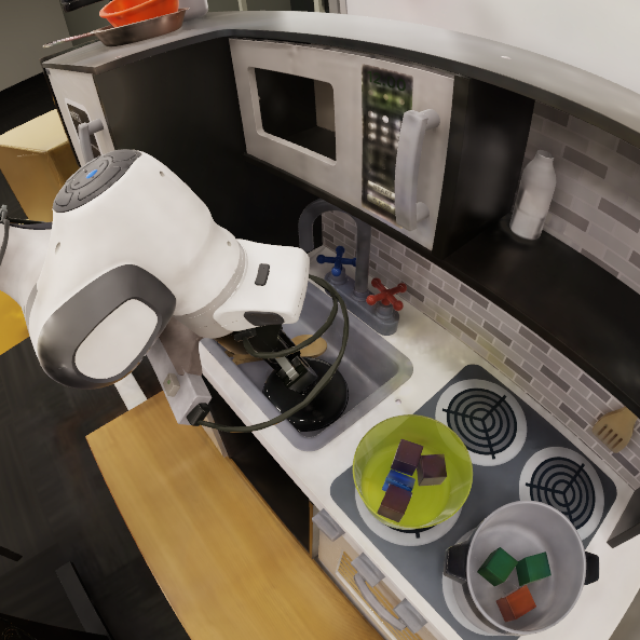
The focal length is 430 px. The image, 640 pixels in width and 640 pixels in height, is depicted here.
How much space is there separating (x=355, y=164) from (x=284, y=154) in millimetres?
109

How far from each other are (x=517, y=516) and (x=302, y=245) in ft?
1.280

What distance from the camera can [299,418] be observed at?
0.542 metres

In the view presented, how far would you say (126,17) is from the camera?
0.379m

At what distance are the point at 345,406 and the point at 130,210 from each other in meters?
0.404

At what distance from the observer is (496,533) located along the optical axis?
0.379 m

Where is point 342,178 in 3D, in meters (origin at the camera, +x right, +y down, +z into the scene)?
(0.024, -0.133, 0.393)

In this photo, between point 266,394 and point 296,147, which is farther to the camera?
point 266,394

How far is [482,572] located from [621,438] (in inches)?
8.44

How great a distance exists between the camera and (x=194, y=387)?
0.351 metres

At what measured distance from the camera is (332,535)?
1.413ft

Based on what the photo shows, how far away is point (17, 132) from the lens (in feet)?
2.888

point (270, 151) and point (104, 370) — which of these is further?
point (270, 151)

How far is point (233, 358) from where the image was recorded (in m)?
0.614

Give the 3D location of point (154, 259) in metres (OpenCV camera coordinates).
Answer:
(-0.112, -0.043, 0.277)

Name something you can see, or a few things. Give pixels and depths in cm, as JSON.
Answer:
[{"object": "metal pan", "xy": [171, 22], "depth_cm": 39.5}, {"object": "microwave", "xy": [397, 127], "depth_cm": 30.9}, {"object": "faucet", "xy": [322, 205], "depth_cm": 48.1}]

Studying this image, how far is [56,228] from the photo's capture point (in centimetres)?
24.5
